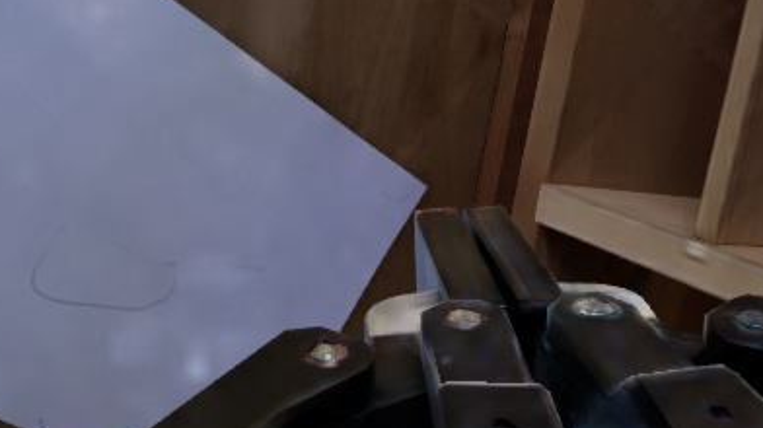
1. lateral delta fingertips to the spot at pixel (160,257)
Use centimetres.
Roughly 8.4cm to the left.
2. Are my finger tips less than 30cm off from the spot at pixel (366,185)?
No.
3. Along the line the hand is pointing, how far ahead of the fingertips does the spot at pixel (160,257) lie in centimetres?
Close to 31.3cm.
